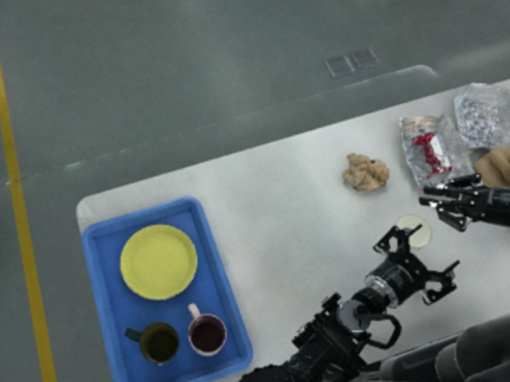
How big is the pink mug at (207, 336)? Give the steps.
Actual span ≈ 8.7 cm
Opposite edges: (207, 313), (207, 355)
Span in the image = 355 − 313 = 42 px
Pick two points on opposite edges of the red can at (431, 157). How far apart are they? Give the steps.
Actual span ≈ 12.6 cm
Opposite edges: (421, 134), (441, 179)
Span in the image = √((441 − 421)² + (179 − 134)²) = 49 px
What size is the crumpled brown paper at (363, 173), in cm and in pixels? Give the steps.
Actual span ≈ 10.0 cm
Opposite edges: (346, 169), (386, 179)
Span in the image = √((386 − 346)² + (179 − 169)²) = 41 px
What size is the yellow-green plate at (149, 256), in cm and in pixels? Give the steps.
Actual span ≈ 18.4 cm
Opposite edges: (120, 261), (197, 261)
Span in the image = 197 − 120 = 77 px
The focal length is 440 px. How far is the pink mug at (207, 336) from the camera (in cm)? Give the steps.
Distance from the camera = focal length × actual span ÷ span in the image = 440 × 8.7 ÷ 42 = 91.1 cm
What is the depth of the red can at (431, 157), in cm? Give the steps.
Distance from the camera = focal length × actual span ÷ span in the image = 440 × 12.6 ÷ 49 = 113.1 cm
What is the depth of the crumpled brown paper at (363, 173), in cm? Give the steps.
Distance from the camera = focal length × actual span ÷ span in the image = 440 × 10.0 ÷ 41 = 107.3 cm
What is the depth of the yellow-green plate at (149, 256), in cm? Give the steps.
Distance from the camera = focal length × actual span ÷ span in the image = 440 × 18.4 ÷ 77 = 105.1 cm
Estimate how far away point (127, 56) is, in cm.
230.5
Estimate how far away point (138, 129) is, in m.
2.121
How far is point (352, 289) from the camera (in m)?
1.047
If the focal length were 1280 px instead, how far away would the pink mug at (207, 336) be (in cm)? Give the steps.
Distance from the camera = focal length × actual span ÷ span in the image = 1280 × 8.7 ÷ 42 = 265.1 cm
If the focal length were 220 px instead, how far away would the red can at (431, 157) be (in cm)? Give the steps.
Distance from the camera = focal length × actual span ÷ span in the image = 220 × 12.6 ÷ 49 = 56.6 cm
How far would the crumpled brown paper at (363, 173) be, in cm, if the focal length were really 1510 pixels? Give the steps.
Distance from the camera = focal length × actual span ÷ span in the image = 1510 × 10.0 ÷ 41 = 368.3 cm
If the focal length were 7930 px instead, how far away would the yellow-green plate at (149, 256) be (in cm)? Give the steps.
Distance from the camera = focal length × actual span ÷ span in the image = 7930 × 18.4 ÷ 77 = 1895.0 cm
